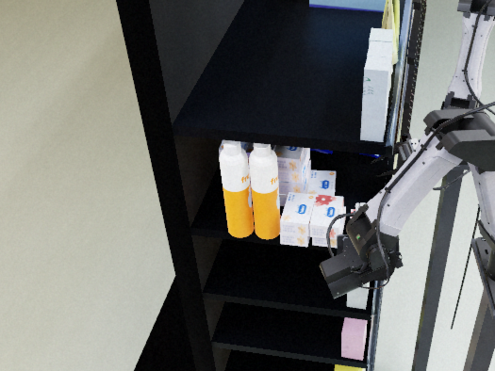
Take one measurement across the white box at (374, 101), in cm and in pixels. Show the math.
Real span ≈ 15.7 cm
Opposite edges: (371, 141), (378, 56)
Span in pixels = √((378 - 371)² + (141 - 56)²) = 85 px
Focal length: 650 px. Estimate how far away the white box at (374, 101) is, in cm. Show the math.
Depth = focal length × real span / span in pixels = 650 × 15.7 / 85 = 120.1 cm
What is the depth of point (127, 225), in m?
3.09
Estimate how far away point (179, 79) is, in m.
1.28
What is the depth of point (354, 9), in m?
1.63
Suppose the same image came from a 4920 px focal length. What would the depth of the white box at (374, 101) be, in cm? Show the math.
Depth = focal length × real span / span in pixels = 4920 × 15.7 / 85 = 908.8 cm
